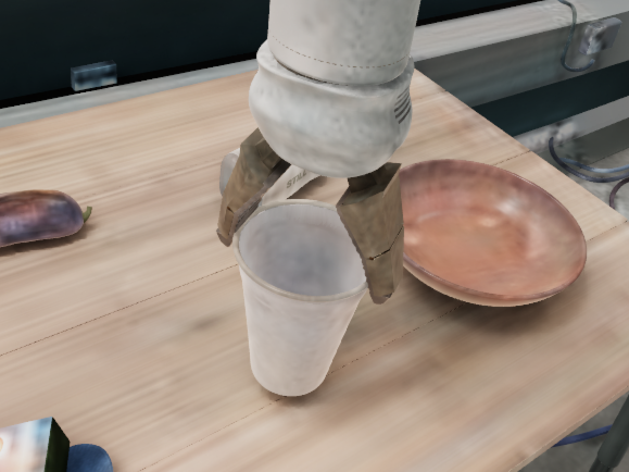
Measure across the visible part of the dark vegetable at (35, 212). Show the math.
Real size ≈ 4.5 cm
Edge pixels: (32, 189), (40, 239)
Size in the image = sqrt((40 - 32)^2 + (239 - 189)^2) = 51 px
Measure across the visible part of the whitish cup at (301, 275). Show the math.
Real size ≈ 14.6 cm
Edge pixels: (290, 199), (318, 386)
Size in the image = sqrt((318 - 290)^2 + (386 - 199)^2) = 189 px
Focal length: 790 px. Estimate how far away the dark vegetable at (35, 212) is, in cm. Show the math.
Distance = focal length * real size / size in the image = 790 * 4.5 / 51 = 69.7 cm
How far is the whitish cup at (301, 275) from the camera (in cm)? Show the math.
Distance = focal length * real size / size in the image = 790 * 14.6 / 189 = 61.0 cm
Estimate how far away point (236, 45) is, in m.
1.107
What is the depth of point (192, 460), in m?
0.570
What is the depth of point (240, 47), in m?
1.115
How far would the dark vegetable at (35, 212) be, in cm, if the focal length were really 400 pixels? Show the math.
Distance = focal length * real size / size in the image = 400 * 4.5 / 51 = 35.3 cm
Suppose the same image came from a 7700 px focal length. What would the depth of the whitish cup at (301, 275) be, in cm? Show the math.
Distance = focal length * real size / size in the image = 7700 * 14.6 / 189 = 594.8 cm
